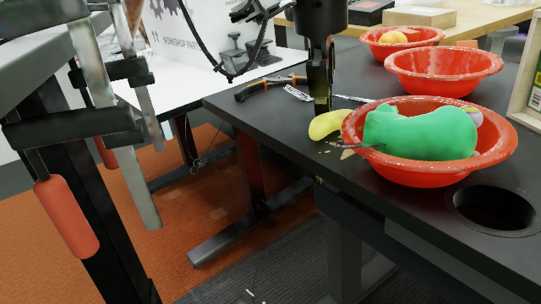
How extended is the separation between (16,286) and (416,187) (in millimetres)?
1508

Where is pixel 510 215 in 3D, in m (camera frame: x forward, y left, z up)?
(0.421, -0.302, -0.080)

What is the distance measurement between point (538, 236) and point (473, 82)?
293mm

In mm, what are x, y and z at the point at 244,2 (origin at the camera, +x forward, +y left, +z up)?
(408, 32, 183)

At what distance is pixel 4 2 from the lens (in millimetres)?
243

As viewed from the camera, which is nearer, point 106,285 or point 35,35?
point 35,35

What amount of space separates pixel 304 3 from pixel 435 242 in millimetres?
319

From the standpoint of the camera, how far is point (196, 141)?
2.117 m

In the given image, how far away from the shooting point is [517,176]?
356mm

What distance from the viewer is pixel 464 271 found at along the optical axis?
0.997ft

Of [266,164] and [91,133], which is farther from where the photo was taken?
[266,164]

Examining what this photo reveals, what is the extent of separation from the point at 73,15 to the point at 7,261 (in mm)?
1565

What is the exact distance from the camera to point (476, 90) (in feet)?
1.818

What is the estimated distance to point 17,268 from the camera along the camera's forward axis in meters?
1.340

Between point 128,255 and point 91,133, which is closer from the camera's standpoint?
point 91,133

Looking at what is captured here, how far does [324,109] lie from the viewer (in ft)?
1.671

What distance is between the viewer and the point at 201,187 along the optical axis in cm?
167.7
